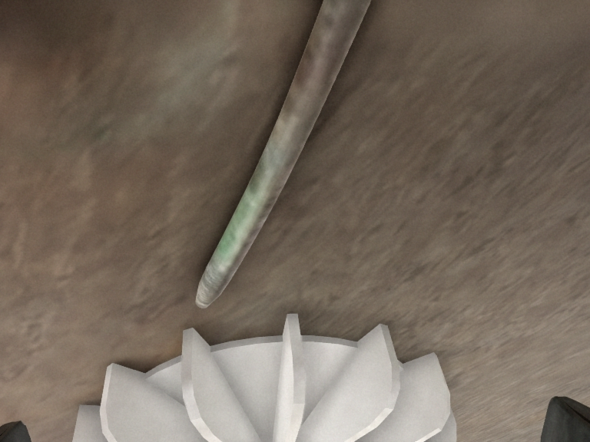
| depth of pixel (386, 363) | 111 mm |
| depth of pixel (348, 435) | 114 mm |
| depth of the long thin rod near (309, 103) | 66 mm |
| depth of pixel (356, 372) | 119 mm |
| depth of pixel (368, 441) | 126 mm |
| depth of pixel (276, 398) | 124 mm |
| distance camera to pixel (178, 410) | 123 mm |
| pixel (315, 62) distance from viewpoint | 62 mm |
